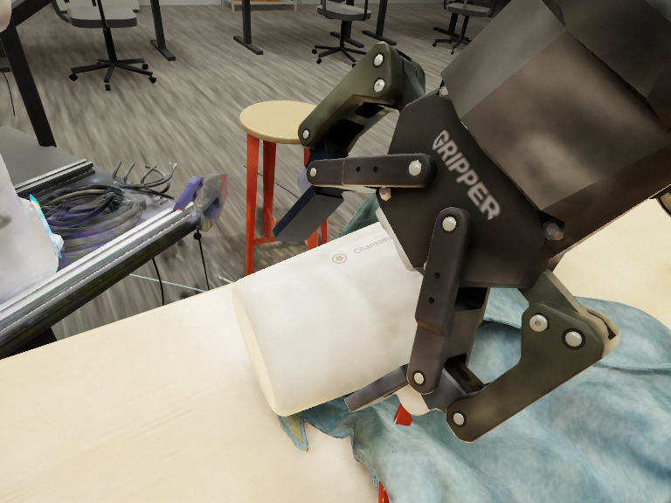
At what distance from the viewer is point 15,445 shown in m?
0.23

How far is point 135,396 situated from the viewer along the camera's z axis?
254 millimetres

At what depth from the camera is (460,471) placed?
209mm

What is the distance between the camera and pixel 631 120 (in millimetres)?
103

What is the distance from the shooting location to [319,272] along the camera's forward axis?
22.6 cm

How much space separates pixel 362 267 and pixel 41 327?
0.52 meters

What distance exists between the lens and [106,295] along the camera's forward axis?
1.60 m

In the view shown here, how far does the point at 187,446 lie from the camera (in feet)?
0.77

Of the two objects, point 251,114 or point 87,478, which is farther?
point 251,114

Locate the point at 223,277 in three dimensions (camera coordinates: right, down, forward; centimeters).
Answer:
(-46.8, 10.7, 174.0)

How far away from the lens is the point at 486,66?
0.12 m

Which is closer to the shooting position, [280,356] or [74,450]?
[280,356]

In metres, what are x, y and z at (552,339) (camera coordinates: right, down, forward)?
(0.064, 0.026, 0.123)

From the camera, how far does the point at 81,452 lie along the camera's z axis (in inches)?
8.87

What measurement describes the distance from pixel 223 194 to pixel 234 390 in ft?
2.06

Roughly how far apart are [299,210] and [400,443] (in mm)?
128

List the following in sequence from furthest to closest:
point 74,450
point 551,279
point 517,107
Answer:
point 74,450 > point 551,279 > point 517,107

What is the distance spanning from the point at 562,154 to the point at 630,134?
0.050ft

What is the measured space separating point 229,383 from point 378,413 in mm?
98

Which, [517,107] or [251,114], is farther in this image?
[251,114]

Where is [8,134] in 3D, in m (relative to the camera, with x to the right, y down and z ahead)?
(-0.701, -0.250, 0.893)

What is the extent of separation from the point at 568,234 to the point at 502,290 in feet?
0.51

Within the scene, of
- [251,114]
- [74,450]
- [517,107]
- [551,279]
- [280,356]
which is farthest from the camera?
[251,114]
